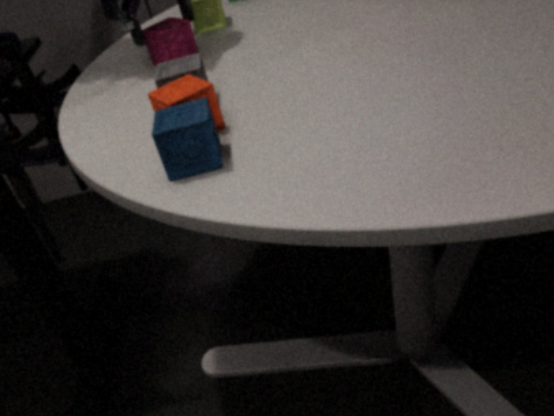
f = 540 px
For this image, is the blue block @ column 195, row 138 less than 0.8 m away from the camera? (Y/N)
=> Y
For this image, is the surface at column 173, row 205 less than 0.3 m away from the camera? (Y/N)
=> N
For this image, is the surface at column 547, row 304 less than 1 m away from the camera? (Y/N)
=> N
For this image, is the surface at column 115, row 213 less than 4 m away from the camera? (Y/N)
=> Y
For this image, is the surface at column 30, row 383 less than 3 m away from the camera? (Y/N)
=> Y
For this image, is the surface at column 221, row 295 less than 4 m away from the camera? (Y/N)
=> Y
